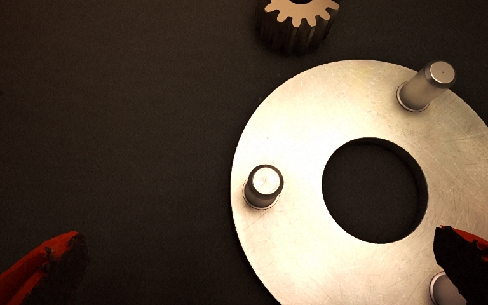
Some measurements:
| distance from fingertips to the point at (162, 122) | 10.2 centimetres |
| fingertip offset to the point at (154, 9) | left: 5.1 centimetres / up: 6.6 centimetres / forward: 13.3 centimetres |
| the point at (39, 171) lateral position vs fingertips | left: 10.3 centimetres |
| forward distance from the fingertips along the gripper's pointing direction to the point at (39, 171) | 7.6 centimetres |
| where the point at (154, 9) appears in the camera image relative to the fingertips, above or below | above |
